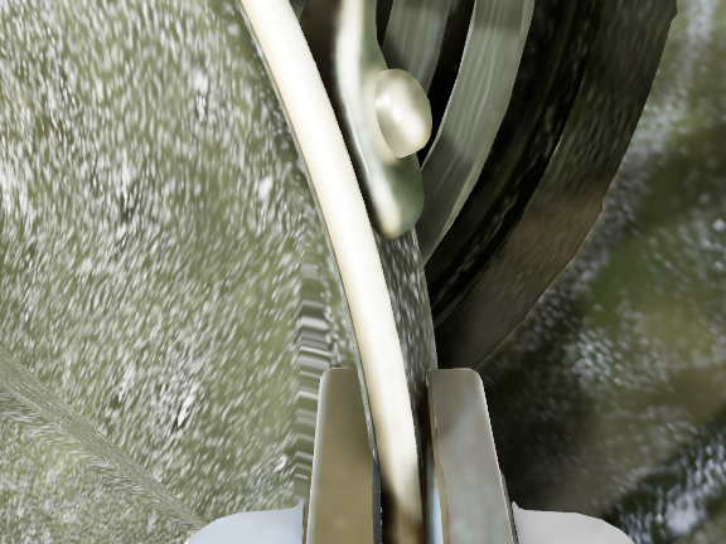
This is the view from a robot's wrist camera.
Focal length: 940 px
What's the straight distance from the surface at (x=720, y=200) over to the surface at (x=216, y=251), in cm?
7.5
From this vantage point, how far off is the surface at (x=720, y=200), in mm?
128
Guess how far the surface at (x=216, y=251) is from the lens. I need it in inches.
5.8
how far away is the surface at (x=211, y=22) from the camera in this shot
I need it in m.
0.135
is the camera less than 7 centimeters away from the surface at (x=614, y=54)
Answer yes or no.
no
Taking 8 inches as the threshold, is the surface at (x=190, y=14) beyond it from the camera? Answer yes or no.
no
